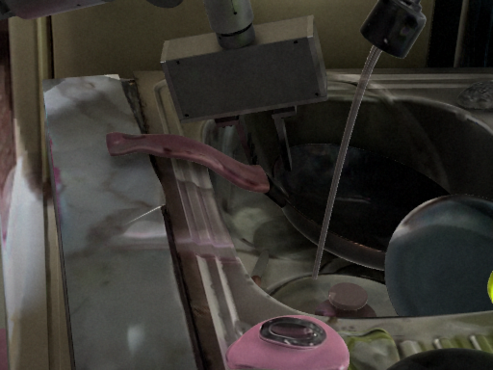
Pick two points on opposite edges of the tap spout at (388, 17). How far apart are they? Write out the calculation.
Real size ~ 4.9 cm
Edges: (372, 8), (417, 35)
Size in the image = sqrt((417 - 372)**2 + (35 - 8)**2) = 52 px
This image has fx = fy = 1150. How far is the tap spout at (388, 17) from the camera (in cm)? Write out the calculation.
Distance = focal length * real size / size in the image = 1150 * 4.9 / 52 = 108.4 cm
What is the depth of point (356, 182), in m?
1.432
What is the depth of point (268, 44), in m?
1.195
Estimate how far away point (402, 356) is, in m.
0.995
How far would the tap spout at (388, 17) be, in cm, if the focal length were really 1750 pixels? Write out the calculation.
Distance = focal length * real size / size in the image = 1750 * 4.9 / 52 = 164.9 cm
